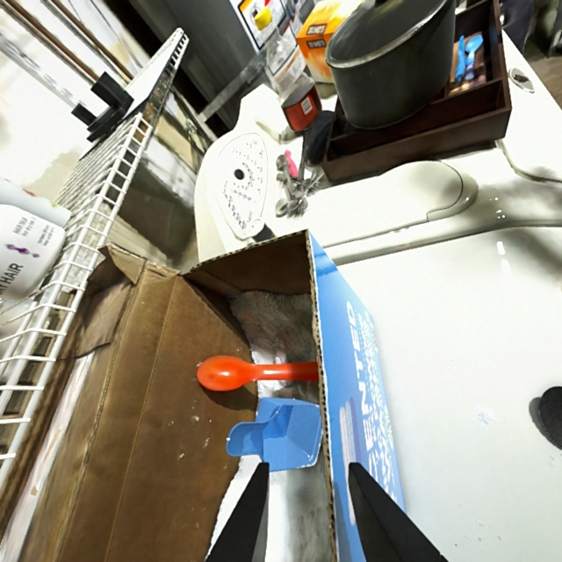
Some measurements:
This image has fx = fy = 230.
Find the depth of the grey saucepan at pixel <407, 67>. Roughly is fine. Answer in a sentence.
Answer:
The grey saucepan at pixel <407, 67> lies at roughly 13 inches from the camera.
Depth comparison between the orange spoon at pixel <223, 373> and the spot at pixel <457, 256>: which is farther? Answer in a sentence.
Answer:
Of the orange spoon at pixel <223, 373> and the spot at pixel <457, 256>, the one with the larger depth is the spot at pixel <457, 256>.
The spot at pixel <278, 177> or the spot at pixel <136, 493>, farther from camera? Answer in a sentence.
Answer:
Looking at the spot at pixel <278, 177> and the spot at pixel <136, 493>, the one further back is the spot at pixel <278, 177>.
